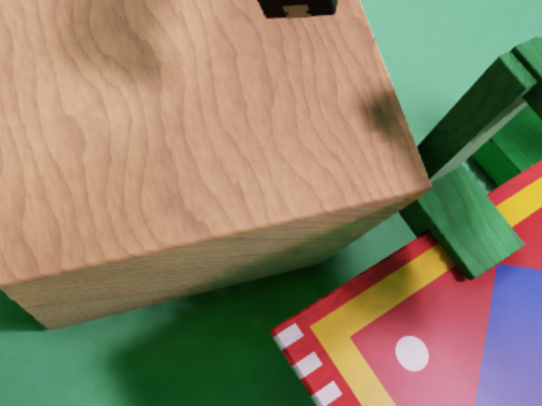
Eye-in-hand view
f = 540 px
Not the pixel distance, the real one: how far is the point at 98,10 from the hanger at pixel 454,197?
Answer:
Approximately 14.4 centimetres
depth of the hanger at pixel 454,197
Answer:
Approximately 21.2 centimetres
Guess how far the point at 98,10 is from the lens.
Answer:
Approximately 17.6 centimetres
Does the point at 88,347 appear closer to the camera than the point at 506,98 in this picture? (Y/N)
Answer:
N
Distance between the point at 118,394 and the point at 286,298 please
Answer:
Approximately 9.2 centimetres
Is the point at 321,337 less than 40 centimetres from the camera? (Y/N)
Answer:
Y
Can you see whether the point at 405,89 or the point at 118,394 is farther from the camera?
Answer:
The point at 405,89
